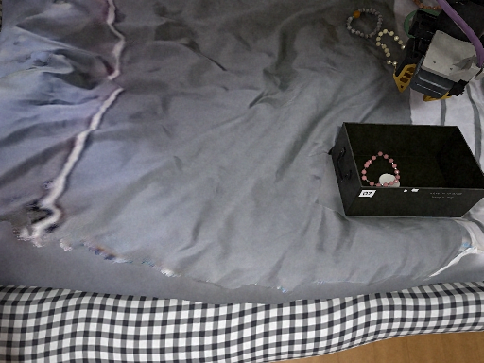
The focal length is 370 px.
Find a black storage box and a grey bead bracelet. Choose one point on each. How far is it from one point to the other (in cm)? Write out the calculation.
Black storage box: pixel (434, 192), depth ~ 49.1 cm
Grey bead bracelet: pixel (349, 27), depth ~ 68.3 cm
Difference across the image ~ 30.3 cm
Depth difference = 68.3 - 49.1 = 19.2 cm
Total distance = sqrt(difference across the image**2 + depth difference**2) = sqrt(30.3**2 + 19.2**2) = 35.9 cm
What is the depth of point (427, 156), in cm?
61.4
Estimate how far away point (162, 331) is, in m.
0.49
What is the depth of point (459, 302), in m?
0.51
